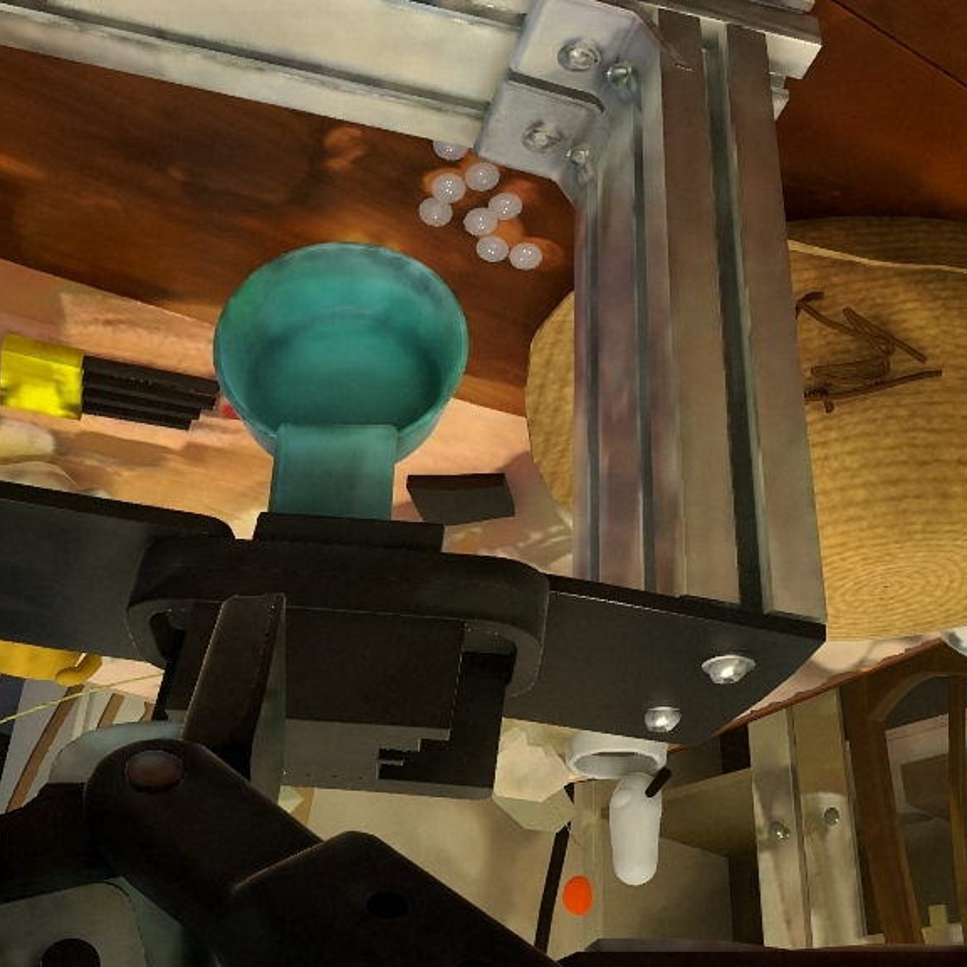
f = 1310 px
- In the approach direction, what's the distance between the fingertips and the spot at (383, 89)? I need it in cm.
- The spot at (383, 89): 34.5 centimeters.
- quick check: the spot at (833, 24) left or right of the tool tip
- Right, as far as I can tell.
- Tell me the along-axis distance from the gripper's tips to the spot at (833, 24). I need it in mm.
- Roughly 363 millimeters.
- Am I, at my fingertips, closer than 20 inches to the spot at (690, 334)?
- Yes
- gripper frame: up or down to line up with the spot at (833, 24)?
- Shift up.
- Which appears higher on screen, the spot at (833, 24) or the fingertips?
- In the photo, the spot at (833, 24) appears higher than the fingertips.
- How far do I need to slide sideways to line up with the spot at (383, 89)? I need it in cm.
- About 3.7 centimeters to the left.
